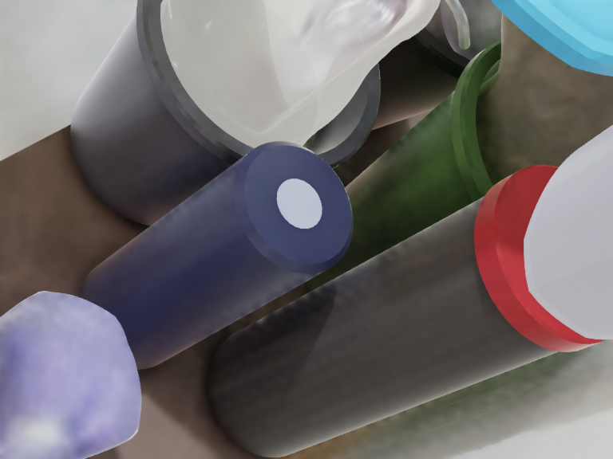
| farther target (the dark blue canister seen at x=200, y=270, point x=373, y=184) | Point x=373, y=184 |
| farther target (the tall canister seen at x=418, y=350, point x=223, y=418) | Point x=223, y=418 |
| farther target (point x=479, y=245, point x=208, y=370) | Point x=208, y=370 |
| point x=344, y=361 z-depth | 74cm |
